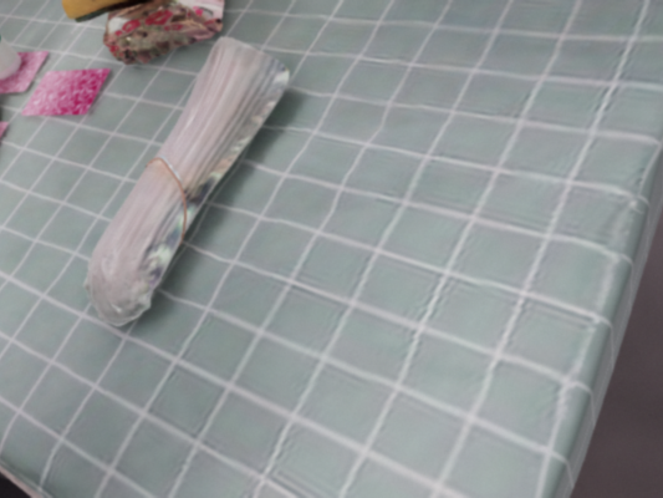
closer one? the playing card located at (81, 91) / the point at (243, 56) The point at (243, 56)
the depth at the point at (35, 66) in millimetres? 678 millimeters
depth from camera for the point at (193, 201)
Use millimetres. 468 millimeters
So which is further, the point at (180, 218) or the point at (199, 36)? The point at (199, 36)
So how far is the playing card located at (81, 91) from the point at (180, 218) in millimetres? 246 millimeters
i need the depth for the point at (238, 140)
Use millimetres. 488 millimeters
